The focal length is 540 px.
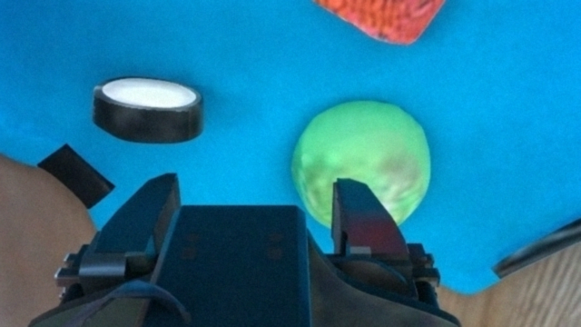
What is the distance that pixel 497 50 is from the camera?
22.1 centimetres

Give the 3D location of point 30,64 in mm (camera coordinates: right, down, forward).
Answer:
(-109, -41, 226)

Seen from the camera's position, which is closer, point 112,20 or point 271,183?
point 112,20

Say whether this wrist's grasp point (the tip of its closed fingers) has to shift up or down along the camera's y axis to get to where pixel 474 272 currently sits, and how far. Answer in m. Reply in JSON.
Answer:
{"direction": "down", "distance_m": 0.041}

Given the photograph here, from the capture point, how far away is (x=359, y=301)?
0.401ft

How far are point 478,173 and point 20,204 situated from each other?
21.7 cm

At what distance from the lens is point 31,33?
0.22 m

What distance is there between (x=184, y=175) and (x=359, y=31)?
0.10 m

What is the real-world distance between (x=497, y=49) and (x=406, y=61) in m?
0.04

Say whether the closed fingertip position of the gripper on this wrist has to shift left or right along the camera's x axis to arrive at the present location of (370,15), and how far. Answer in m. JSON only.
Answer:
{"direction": "right", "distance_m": 0.039}

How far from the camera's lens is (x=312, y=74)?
8.83 inches

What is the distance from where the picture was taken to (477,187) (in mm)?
251

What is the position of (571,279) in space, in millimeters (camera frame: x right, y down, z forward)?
(144, 60, 278)

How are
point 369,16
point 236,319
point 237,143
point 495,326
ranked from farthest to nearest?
point 495,326 > point 237,143 > point 369,16 > point 236,319

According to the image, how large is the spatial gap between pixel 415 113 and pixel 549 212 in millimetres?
85

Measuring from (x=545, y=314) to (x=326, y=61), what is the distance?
0.608 feet

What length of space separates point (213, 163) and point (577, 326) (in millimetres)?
215

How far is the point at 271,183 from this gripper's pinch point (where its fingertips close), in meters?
0.07

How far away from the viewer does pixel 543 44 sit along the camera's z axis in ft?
0.72

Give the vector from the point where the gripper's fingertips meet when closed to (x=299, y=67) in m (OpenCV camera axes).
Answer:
(0.014, -0.053, 0.037)

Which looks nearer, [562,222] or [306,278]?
[306,278]

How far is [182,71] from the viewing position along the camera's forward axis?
22.6 cm

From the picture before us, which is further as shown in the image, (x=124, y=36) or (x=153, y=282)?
(x=124, y=36)

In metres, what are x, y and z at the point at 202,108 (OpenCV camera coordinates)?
(-0.034, -0.021, 0.211)

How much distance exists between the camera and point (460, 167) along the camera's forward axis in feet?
0.81

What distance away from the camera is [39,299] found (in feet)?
0.94

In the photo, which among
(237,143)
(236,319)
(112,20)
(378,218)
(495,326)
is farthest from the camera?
(495,326)
